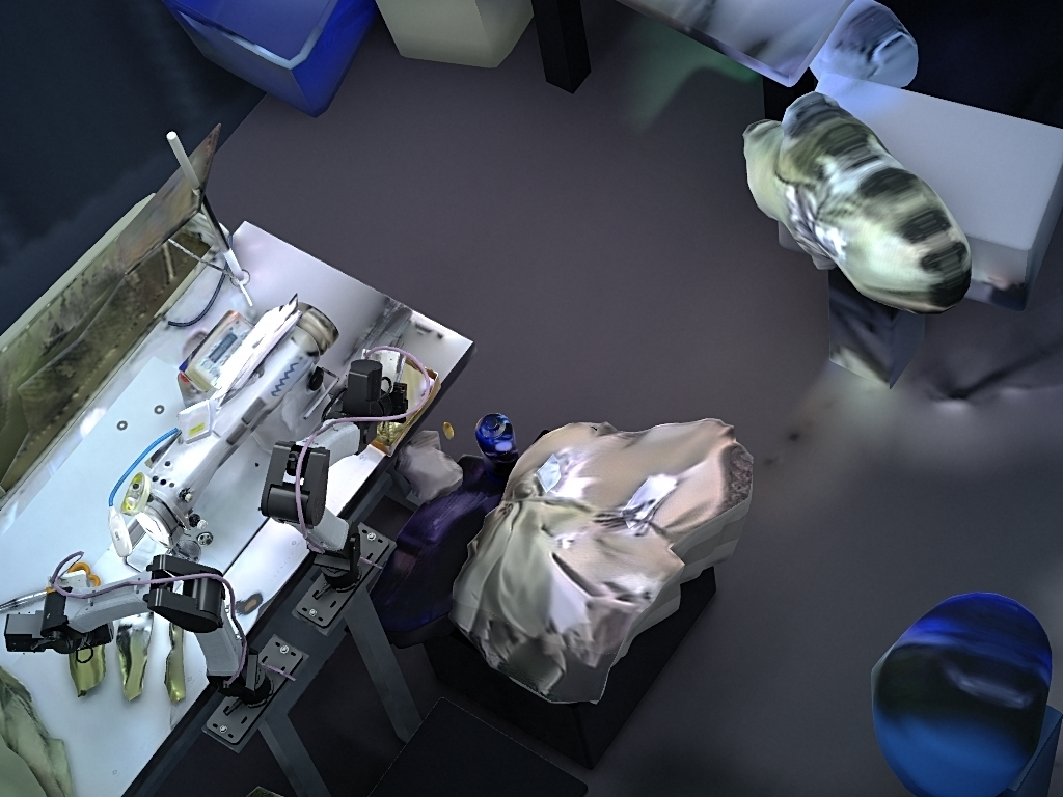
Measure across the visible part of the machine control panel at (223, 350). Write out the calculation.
Real size ≈ 15.4 cm
Edges: (193, 386), (249, 320)
Size in pixels = √((249 − 193)² + (386 − 320)²) = 87 px
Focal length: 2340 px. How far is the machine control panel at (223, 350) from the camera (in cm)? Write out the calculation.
Distance = focal length × real size ÷ size in pixels = 2340 × 15.4 ÷ 87 = 414.2 cm
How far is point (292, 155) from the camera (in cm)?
562.2
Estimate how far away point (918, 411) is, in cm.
506.6
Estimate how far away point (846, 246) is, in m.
4.472
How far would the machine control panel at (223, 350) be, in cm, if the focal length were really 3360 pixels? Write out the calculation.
Distance = focal length × real size ÷ size in pixels = 3360 × 15.4 ÷ 87 = 594.8 cm
